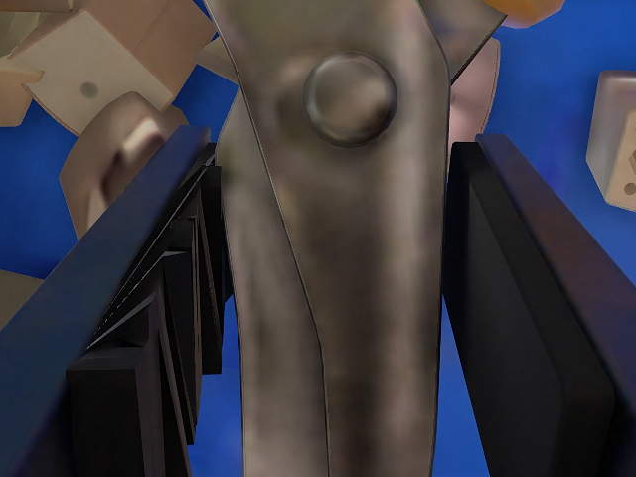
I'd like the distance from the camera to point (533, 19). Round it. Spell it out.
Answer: Seven centimetres.
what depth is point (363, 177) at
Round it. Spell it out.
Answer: Seven centimetres.
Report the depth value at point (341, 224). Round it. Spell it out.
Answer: Seven centimetres.
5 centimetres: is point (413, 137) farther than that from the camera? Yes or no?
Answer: Yes.
